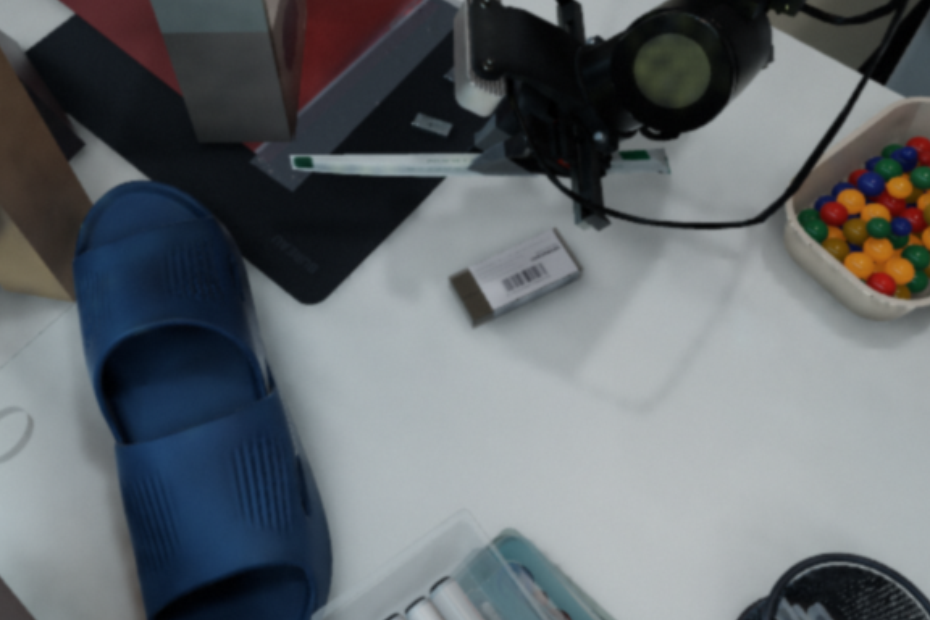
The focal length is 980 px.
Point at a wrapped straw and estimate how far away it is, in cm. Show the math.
Pixel: (428, 165)
Edges: (292, 164), (467, 164)
Size in the image = 467 - 292 = 175 px
True size ≈ 12.1 cm
Depth = focal length * true size / size in the image = 980 * 12.1 / 175 = 67.8 cm
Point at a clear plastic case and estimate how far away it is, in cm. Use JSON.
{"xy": [485, 580], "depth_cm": 54.2}
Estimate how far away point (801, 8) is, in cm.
54.6
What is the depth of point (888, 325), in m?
0.674
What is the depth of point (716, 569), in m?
0.598
